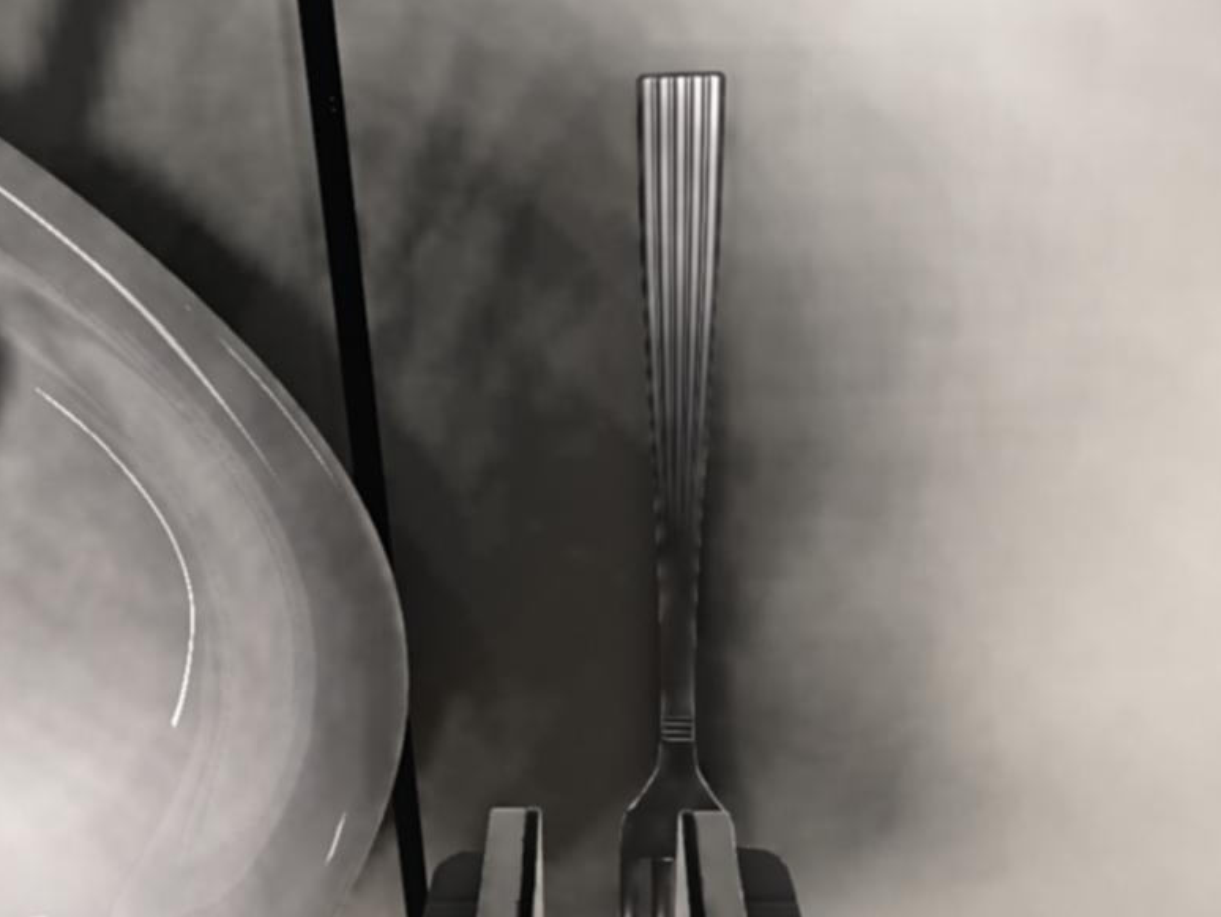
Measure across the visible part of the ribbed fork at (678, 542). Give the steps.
True size ≈ 15.7 cm
Endpoints: (671, 883), (688, 72)
Apparent size = √((688 − 671)² + (883 − 72)²) = 811 px
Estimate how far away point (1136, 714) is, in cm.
20.3
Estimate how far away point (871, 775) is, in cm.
21.4
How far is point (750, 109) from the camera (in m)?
0.169
